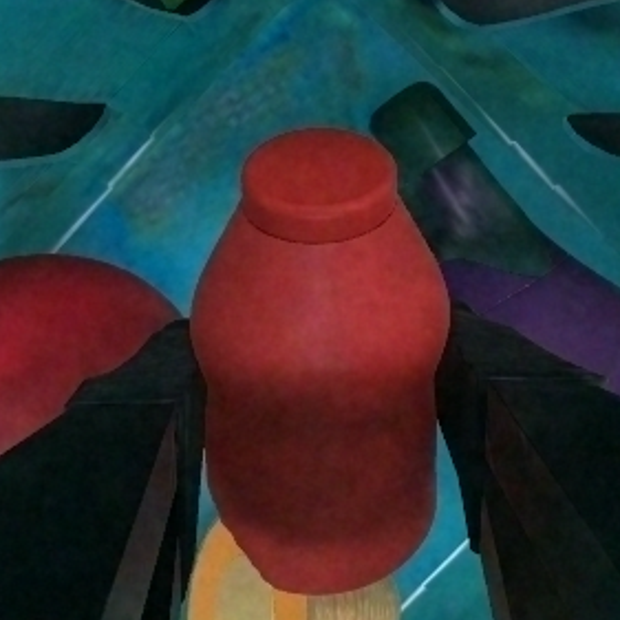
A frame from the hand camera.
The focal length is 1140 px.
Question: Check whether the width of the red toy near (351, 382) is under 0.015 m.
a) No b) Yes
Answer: a)

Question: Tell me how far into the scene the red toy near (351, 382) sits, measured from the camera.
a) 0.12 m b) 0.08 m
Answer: a)

